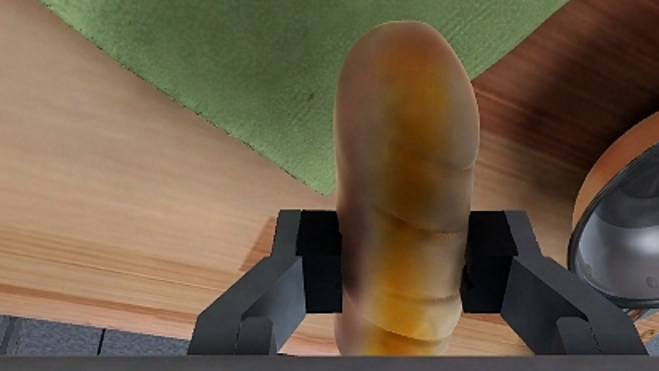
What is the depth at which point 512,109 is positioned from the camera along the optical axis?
0.182 m

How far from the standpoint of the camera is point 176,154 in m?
0.179

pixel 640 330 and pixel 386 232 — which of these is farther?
pixel 640 330

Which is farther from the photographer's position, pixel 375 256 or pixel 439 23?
pixel 439 23

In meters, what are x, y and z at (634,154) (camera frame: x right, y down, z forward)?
(0.091, -0.009, 0.167)

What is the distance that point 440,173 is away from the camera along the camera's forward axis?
10.2 cm

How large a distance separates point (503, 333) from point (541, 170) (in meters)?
0.105

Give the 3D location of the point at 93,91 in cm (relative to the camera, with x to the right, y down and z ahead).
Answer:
(-6.4, -2.6, 16.2)

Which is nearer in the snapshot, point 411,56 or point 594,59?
point 411,56

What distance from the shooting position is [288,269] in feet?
0.378

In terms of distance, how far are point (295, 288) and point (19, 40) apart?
0.096 meters

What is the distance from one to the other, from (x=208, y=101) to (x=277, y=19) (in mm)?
29

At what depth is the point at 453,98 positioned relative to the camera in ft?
0.317

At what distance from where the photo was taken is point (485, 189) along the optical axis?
20.6cm

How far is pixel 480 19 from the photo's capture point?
150mm

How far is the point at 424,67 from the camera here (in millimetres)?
95

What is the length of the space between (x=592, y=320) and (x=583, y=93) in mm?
102
